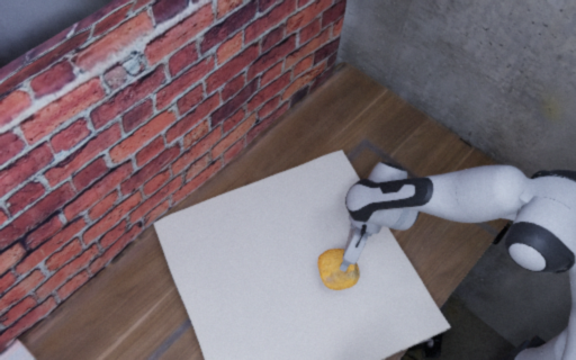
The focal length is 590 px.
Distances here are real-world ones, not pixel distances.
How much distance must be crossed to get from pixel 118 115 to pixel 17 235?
33.1 centimetres

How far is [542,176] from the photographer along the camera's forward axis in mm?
1123

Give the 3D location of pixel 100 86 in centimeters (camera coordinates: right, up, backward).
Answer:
(-37.3, 18.7, -118.4)

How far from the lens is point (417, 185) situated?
1225 mm

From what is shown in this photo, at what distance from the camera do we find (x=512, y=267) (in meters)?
2.136

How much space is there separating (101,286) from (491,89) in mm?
1214

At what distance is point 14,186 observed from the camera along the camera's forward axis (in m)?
1.163

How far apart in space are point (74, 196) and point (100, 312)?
1.271 ft

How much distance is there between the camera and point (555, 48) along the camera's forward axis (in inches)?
58.24

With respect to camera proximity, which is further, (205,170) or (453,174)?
(205,170)

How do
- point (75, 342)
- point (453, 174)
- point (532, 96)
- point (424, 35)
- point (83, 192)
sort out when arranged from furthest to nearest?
point (424, 35) → point (532, 96) → point (75, 342) → point (83, 192) → point (453, 174)

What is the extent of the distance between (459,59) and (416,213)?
1.864ft

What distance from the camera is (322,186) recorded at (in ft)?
5.820

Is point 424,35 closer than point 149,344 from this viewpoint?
No

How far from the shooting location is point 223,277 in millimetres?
1610

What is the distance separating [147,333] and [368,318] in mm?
576

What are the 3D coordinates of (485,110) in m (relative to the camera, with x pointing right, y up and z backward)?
(0.586, 0.205, -1.766)

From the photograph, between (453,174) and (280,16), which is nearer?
(453,174)

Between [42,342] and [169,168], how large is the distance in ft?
1.788

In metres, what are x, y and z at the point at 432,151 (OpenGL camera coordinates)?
(0.456, 0.090, -1.875)

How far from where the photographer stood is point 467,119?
1.840 meters

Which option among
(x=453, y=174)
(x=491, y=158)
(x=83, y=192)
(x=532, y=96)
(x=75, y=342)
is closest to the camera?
(x=453, y=174)

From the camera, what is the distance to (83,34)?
1.061 meters
